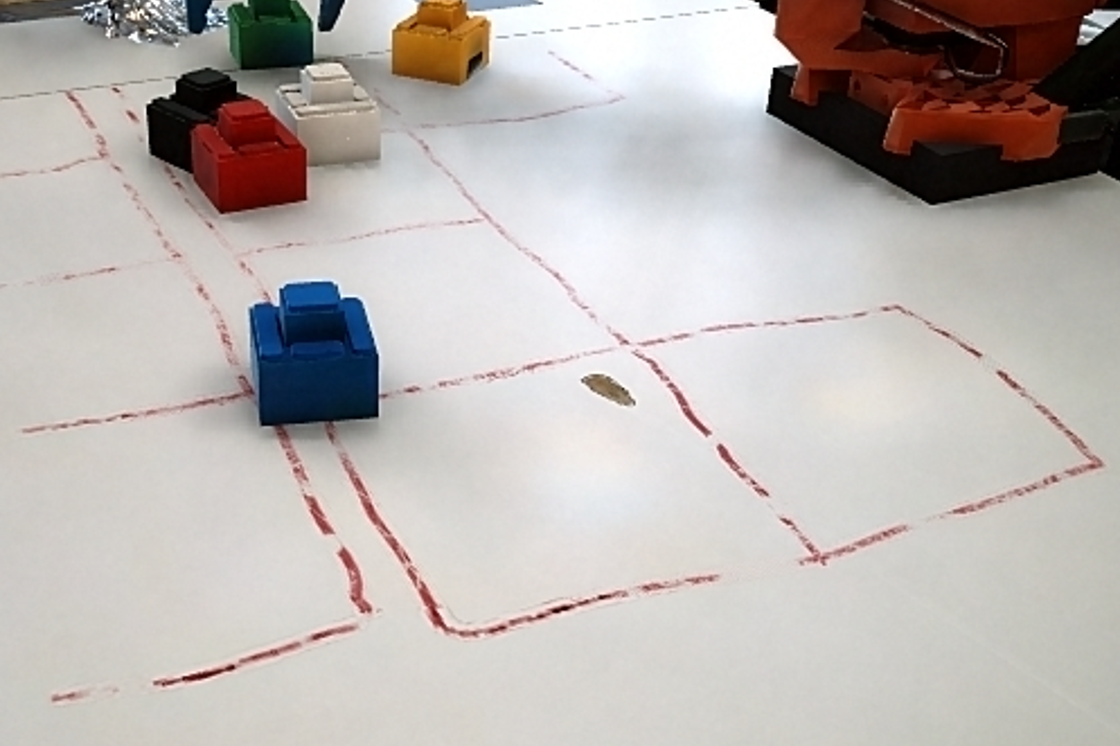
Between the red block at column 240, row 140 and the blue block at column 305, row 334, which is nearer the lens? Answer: blue block
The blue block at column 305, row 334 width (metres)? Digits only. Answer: 0.034
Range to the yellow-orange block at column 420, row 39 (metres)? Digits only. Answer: 0.625
